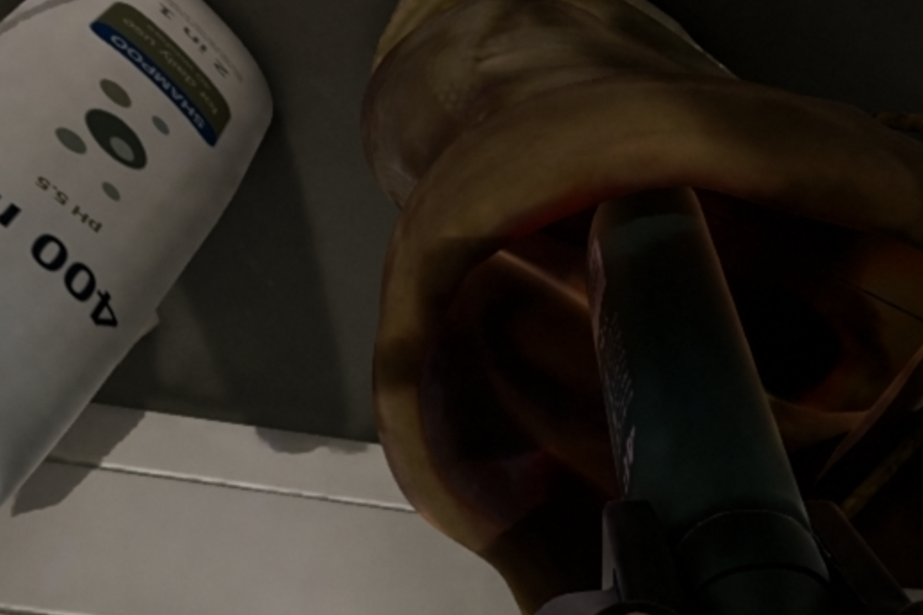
The white bottle seen at (123,70) is located 193 mm from the end effector's fingertips.
